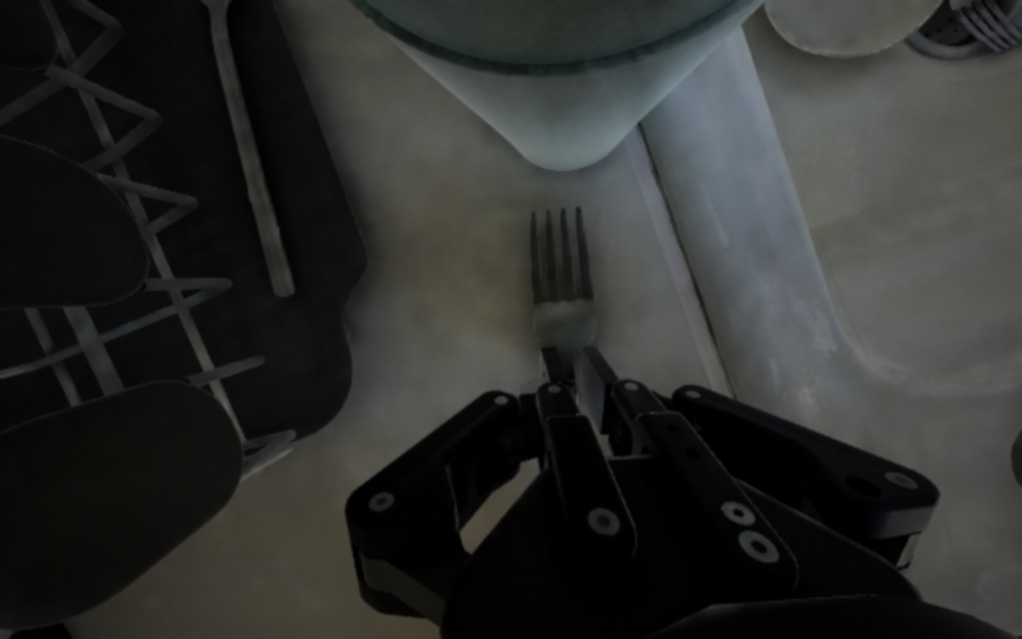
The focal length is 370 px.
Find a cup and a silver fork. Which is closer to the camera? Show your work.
Cup: at (538, 109), depth ≈ 6.7 cm
Silver fork: at (577, 317), depth ≈ 16.8 cm
Compare the depths: 6.7 < 16.8
Answer: cup
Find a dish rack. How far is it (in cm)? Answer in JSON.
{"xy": [118, 504], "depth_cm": 7.7}
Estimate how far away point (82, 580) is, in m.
0.068
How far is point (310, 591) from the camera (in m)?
0.236
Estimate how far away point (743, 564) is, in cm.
6.1
